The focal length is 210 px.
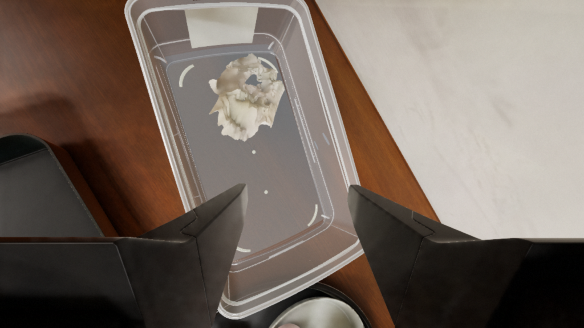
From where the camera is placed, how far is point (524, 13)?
0.197m

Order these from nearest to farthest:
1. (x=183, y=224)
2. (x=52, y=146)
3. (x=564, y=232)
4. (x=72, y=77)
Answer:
1. (x=183, y=224)
2. (x=52, y=146)
3. (x=72, y=77)
4. (x=564, y=232)

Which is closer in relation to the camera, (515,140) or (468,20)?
(468,20)

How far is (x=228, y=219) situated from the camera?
0.079m

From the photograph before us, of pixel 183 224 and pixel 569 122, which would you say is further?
pixel 569 122

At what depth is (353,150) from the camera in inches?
14.97

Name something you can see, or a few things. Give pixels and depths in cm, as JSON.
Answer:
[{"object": "white crumpled tissue", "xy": [232, 87], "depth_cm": 27.4}]

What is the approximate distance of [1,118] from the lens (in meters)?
0.230

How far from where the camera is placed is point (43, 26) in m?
0.246

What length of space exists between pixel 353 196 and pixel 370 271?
34.7 cm

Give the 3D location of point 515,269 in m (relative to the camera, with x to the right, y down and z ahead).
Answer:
(0.039, 0.018, 0.037)

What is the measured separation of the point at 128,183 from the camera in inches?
10.44

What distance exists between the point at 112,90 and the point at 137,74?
0.116 feet

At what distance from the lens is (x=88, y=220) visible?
248 millimetres

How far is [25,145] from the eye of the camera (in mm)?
220

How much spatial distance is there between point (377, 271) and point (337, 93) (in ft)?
1.118

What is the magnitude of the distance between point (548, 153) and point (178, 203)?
1.472 feet

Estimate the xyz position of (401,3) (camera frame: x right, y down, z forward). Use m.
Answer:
(0.139, -0.204, 0.271)
